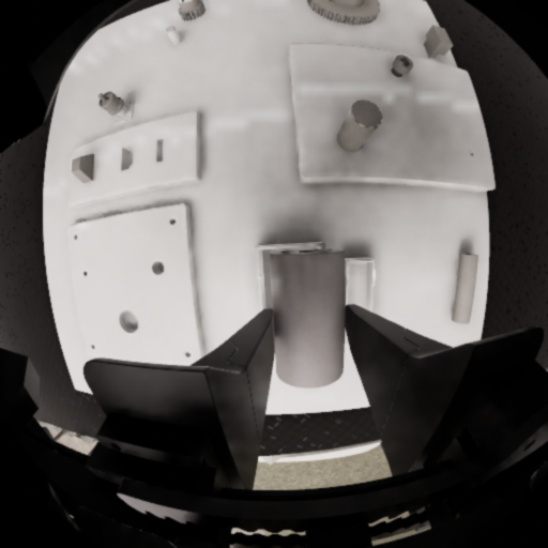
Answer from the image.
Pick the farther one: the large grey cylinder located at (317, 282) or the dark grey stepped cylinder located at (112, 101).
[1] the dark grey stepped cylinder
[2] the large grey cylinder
1
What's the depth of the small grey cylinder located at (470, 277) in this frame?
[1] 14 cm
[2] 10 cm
1
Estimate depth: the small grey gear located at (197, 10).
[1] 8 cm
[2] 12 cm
2
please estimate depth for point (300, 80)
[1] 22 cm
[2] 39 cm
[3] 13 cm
3
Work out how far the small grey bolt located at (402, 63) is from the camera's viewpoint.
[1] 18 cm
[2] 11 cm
2
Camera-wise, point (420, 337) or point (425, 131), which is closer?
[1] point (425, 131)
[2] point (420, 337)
2
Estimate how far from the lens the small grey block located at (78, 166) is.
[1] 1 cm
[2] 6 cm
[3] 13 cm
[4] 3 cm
3
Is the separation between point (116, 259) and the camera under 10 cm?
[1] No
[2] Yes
1
